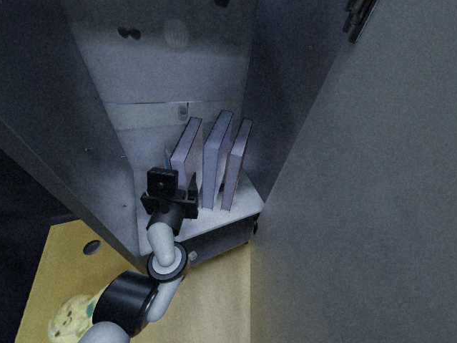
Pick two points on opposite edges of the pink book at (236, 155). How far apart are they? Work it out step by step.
True size ≈ 27.8 cm
Edges: (223, 209), (246, 118)
Size in the image = √((246 − 223)² + (209 − 118)²) = 94 px
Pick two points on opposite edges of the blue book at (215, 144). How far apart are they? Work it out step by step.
True size ≈ 28.4 cm
Edges: (205, 208), (221, 110)
Size in the image = √((221 − 205)² + (208 − 110)²) = 99 px
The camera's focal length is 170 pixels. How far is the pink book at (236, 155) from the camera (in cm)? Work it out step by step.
Distance = focal length × true size ÷ size in the image = 170 × 27.8 ÷ 94 = 50.3 cm
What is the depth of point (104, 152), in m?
0.325
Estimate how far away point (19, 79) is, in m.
0.149
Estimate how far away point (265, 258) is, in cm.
43.9
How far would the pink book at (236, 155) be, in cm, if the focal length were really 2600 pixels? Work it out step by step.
Distance = focal length × true size ÷ size in the image = 2600 × 27.8 ÷ 94 = 768.9 cm
